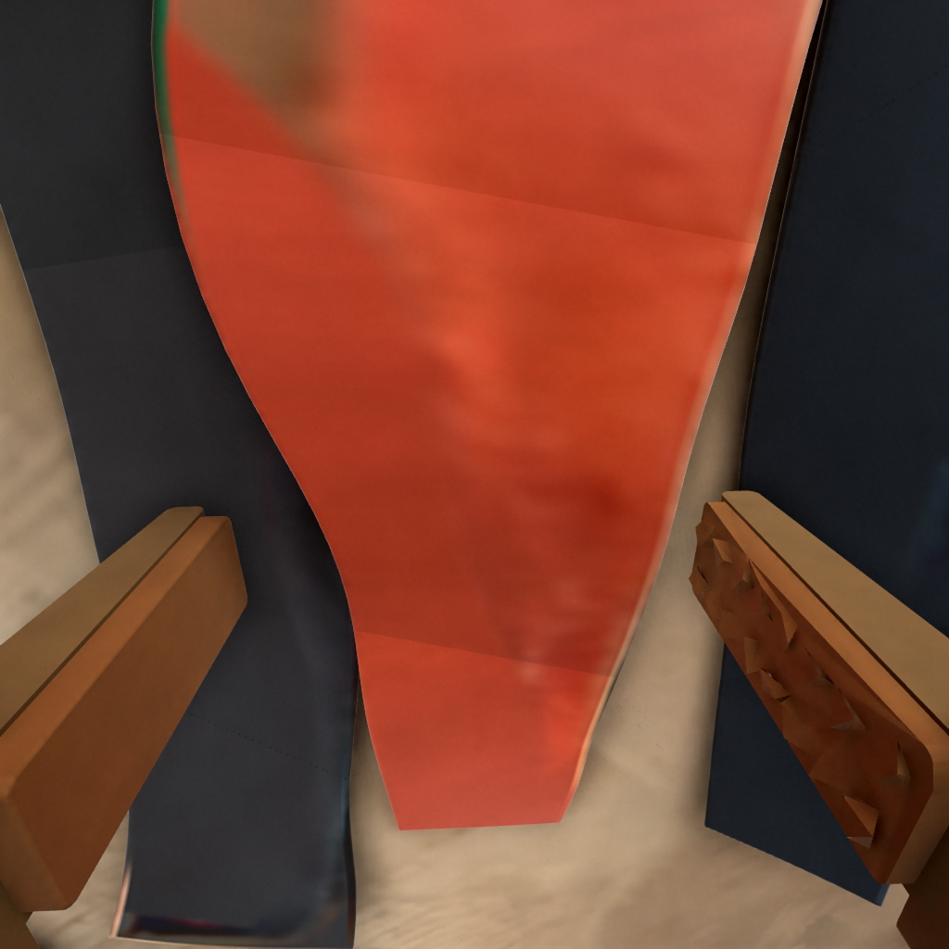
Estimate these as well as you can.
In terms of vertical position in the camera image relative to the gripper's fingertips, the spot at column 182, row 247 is further up.
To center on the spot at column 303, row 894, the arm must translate left.
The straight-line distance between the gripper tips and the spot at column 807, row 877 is 11 centimeters.
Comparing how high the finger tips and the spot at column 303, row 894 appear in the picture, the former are higher.
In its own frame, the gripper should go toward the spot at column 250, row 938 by 4 centimeters to the left and 9 centimeters down.
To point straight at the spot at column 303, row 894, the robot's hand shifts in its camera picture down.
